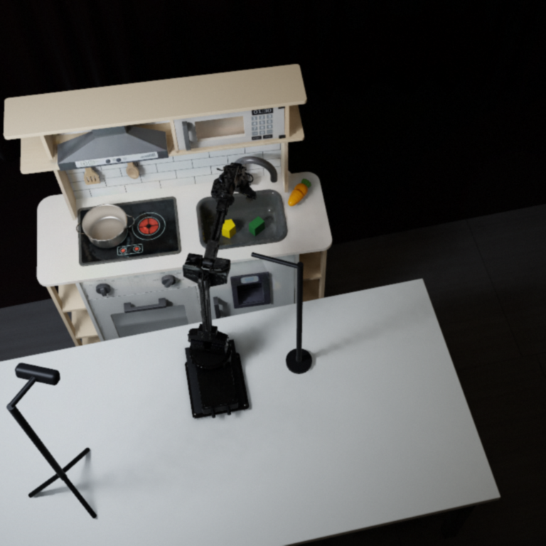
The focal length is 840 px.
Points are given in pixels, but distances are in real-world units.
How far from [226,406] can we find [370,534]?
25.85 inches

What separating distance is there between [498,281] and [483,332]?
0.679ft

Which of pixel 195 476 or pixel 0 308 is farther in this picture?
pixel 0 308

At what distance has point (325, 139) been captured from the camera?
3211 mm

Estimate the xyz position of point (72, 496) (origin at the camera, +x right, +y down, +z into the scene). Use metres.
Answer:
(-0.493, 0.551, 2.072)

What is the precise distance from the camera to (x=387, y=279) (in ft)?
9.491

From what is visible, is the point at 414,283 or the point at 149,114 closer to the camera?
the point at 149,114

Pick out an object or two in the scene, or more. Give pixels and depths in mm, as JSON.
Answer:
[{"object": "silver pot", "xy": [109, 230], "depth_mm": 2336}, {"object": "microwave door", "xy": [191, 133], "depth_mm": 2092}, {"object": "tap spout", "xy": [257, 159], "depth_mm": 2280}, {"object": "orange carrot", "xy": [301, 191], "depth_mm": 2360}]

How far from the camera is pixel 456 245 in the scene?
2957mm

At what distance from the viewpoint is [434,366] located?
7.325 feet

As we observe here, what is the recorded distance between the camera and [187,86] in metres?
2.071

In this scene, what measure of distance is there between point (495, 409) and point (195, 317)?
0.982 meters

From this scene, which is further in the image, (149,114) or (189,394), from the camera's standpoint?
(189,394)

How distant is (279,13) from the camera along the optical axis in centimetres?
295.2

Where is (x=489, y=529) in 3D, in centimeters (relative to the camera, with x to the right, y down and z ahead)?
(63.0, 74.6, 244.8)

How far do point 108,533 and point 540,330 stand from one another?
154.9cm

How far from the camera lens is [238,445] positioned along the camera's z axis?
2.131m

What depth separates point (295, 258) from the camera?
232.5cm
